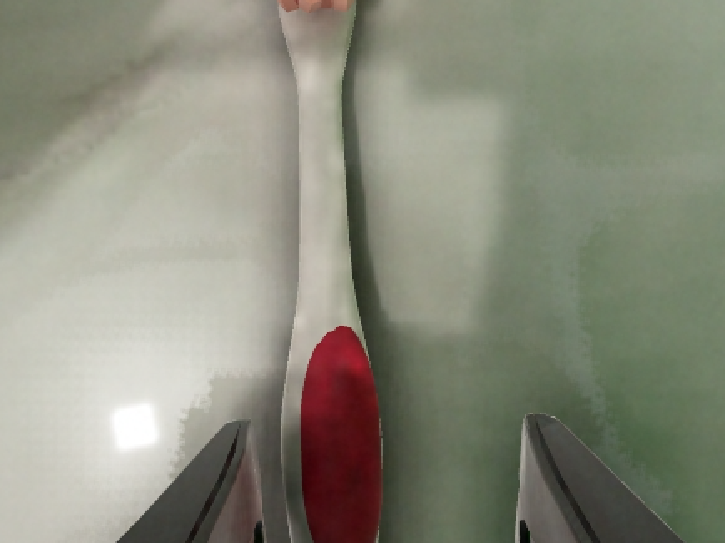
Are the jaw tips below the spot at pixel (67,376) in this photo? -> yes
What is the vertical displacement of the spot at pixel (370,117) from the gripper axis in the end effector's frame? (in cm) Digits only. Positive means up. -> +3.3
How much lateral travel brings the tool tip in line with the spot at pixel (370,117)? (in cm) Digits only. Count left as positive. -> +0.2
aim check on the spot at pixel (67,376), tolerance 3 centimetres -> no
